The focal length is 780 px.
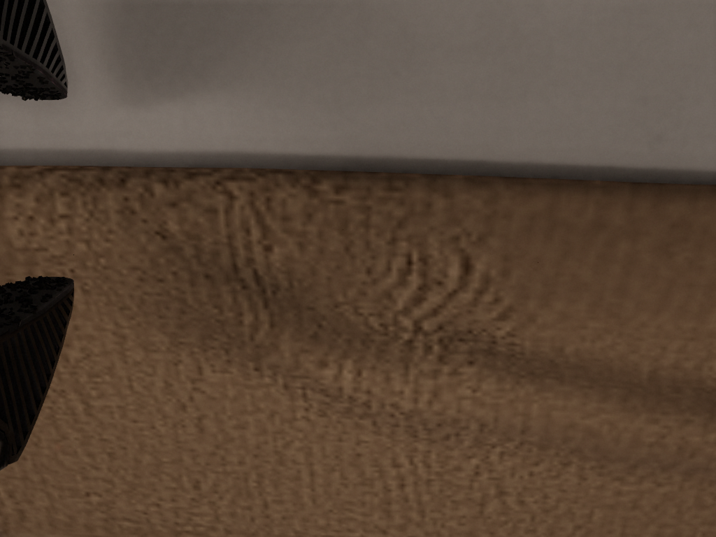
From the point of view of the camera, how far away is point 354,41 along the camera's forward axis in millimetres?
200

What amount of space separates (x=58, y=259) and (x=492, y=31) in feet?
0.47

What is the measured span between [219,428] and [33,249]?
86mm

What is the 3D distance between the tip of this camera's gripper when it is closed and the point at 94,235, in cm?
3.4

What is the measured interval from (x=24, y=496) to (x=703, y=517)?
0.25 meters

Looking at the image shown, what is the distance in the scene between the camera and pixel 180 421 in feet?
0.88

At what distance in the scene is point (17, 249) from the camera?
235 millimetres

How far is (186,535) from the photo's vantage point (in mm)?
302

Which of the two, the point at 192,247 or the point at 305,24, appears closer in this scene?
the point at 305,24

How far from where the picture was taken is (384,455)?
0.884ft

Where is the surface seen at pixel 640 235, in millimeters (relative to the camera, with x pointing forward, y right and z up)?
(217, 78, 9)

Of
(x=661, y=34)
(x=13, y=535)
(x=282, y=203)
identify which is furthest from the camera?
(x=13, y=535)

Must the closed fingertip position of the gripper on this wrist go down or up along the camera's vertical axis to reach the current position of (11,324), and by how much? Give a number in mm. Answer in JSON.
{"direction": "down", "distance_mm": 31}

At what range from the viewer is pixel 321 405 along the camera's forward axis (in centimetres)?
25.9

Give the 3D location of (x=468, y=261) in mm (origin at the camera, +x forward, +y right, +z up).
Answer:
(226, 32, 2)

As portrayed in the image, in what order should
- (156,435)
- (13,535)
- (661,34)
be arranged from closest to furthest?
(661,34) < (156,435) < (13,535)

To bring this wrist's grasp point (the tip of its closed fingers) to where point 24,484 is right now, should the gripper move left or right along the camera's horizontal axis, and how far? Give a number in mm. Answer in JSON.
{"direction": "left", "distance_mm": 48}

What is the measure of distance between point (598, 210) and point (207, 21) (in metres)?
0.12

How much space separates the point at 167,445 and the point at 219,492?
0.03 m

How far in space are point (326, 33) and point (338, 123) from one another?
2.4 cm

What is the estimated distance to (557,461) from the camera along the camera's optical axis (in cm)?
26.4

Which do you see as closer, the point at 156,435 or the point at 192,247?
the point at 192,247

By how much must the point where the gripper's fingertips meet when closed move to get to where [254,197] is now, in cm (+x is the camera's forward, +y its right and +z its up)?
(2.3, 4.7, 0.0)

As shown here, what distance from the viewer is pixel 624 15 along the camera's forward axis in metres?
0.19

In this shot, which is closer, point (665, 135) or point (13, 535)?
point (665, 135)

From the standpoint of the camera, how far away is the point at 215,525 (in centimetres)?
29.7

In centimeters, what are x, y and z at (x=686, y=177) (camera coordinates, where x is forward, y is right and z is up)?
(21.2, 8.9, 2.5)
